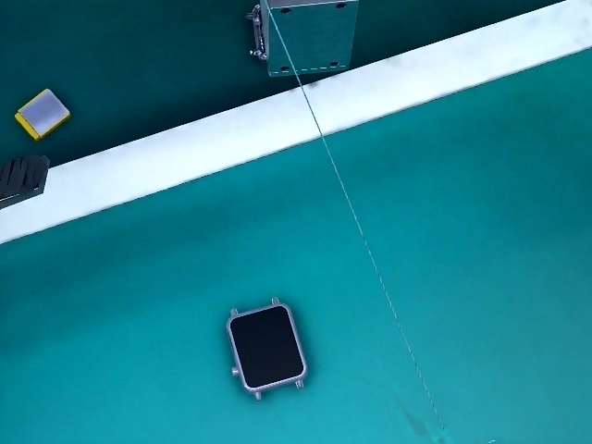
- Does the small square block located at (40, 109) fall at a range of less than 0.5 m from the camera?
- no
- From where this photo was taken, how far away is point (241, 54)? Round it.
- 0.83 m
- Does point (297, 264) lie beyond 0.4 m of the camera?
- yes
